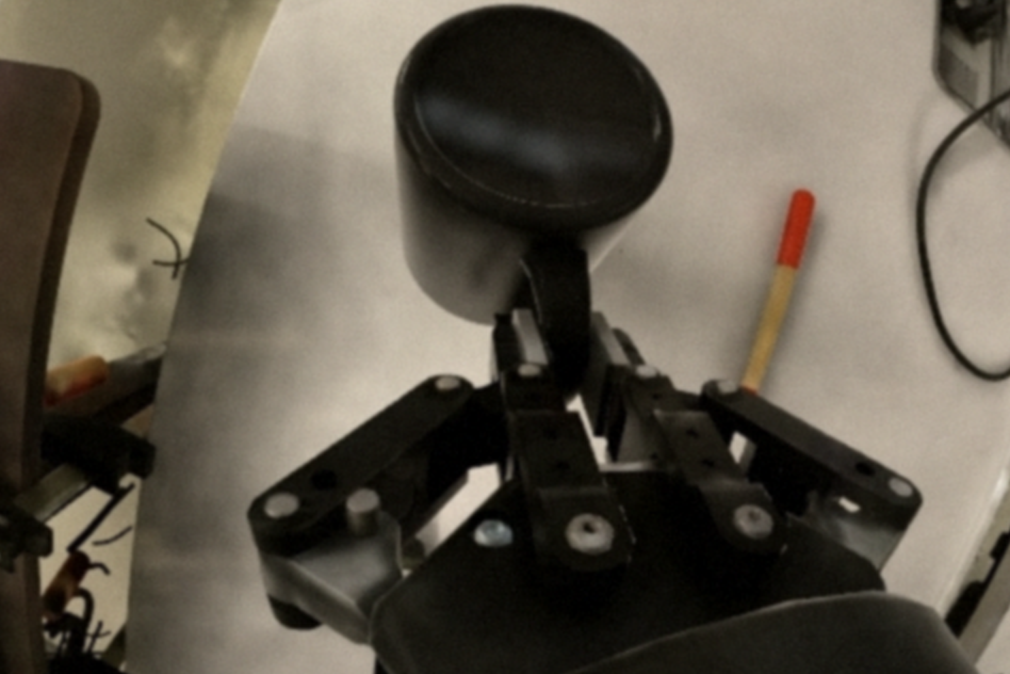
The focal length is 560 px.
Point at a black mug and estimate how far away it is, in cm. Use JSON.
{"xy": [567, 141], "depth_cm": 14.9}
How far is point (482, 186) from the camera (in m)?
0.140
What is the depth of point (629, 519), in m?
0.086
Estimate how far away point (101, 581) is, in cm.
108.2
